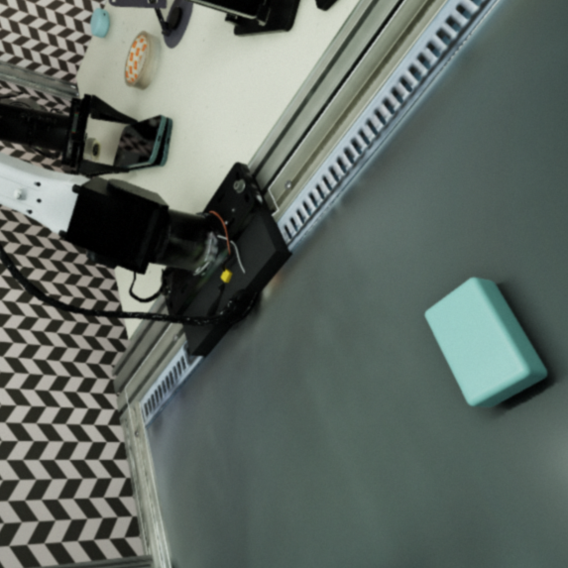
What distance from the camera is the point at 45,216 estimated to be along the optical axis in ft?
1.96

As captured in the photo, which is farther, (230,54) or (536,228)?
(230,54)

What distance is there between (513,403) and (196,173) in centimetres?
48.4

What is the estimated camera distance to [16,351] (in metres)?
0.82

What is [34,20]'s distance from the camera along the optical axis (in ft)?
3.80

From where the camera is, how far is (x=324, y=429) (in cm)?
53.6

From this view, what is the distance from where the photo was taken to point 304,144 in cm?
59.7

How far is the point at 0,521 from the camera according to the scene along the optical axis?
26.36 inches

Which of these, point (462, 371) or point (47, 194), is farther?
point (47, 194)

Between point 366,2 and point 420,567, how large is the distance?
1.522 ft

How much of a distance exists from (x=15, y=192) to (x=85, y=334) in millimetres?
375

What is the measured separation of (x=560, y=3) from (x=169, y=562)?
654 millimetres

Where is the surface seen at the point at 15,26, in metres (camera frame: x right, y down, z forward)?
(-0.553, -0.532, 1.155)

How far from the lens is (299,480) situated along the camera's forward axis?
0.55 meters

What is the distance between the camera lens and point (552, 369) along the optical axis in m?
0.39

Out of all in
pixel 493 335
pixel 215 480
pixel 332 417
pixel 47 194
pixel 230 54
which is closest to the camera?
pixel 493 335

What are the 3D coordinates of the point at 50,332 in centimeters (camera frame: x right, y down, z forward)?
(-35.2, 7.3, 87.4)
